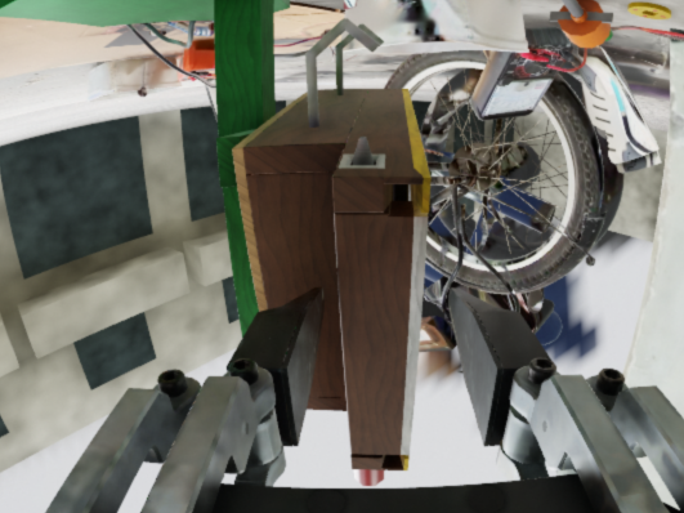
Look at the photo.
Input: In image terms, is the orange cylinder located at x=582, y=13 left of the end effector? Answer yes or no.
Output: no
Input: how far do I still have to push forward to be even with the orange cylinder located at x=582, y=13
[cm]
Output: about 25.8 cm
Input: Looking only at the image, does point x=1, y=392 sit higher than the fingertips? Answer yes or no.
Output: no
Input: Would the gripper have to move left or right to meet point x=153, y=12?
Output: left
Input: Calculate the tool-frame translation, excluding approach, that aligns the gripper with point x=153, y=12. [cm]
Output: 12.4 cm left, 12.9 cm up
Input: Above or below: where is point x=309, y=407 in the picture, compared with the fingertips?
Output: below
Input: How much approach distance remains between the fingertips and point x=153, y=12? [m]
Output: about 0.096 m
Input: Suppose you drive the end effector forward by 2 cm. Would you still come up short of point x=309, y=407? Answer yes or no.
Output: yes
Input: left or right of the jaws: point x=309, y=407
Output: left
